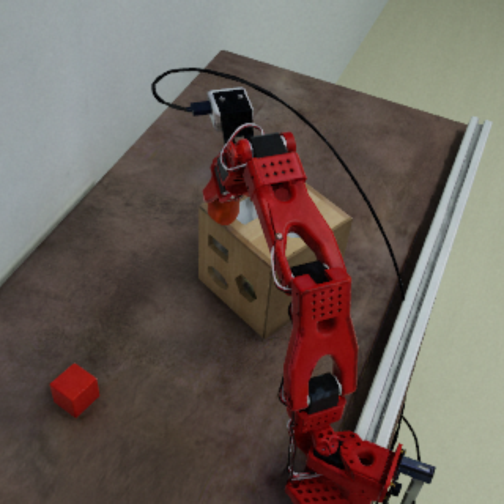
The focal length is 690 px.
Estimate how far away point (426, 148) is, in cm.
122.6
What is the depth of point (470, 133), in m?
1.21
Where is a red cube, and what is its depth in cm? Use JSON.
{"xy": [81, 388], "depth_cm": 77.0}
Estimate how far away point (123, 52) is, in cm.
105.0
